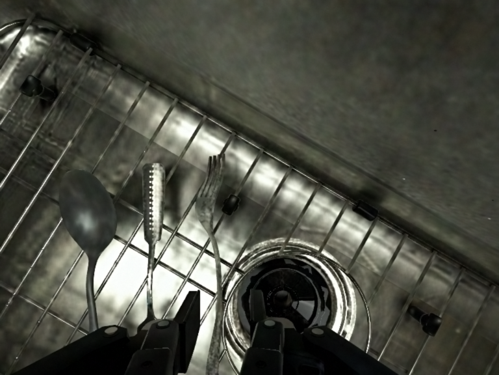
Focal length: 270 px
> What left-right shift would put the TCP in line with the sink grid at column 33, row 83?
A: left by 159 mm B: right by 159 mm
A
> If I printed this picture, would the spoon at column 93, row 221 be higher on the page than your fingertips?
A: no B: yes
B
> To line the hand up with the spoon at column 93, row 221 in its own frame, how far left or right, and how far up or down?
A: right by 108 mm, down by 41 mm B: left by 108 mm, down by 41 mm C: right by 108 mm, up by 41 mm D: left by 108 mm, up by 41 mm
D
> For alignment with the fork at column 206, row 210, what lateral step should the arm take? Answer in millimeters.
Left by 18 mm
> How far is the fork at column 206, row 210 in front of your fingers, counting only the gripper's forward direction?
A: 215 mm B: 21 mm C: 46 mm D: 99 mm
C
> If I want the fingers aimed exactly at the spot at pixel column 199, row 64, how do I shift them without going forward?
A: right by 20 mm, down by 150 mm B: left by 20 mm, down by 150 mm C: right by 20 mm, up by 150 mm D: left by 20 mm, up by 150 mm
D
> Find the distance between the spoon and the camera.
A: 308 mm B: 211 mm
B
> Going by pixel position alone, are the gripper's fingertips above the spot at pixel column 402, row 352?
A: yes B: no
A
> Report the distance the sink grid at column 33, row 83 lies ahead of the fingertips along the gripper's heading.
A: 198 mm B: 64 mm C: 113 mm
B
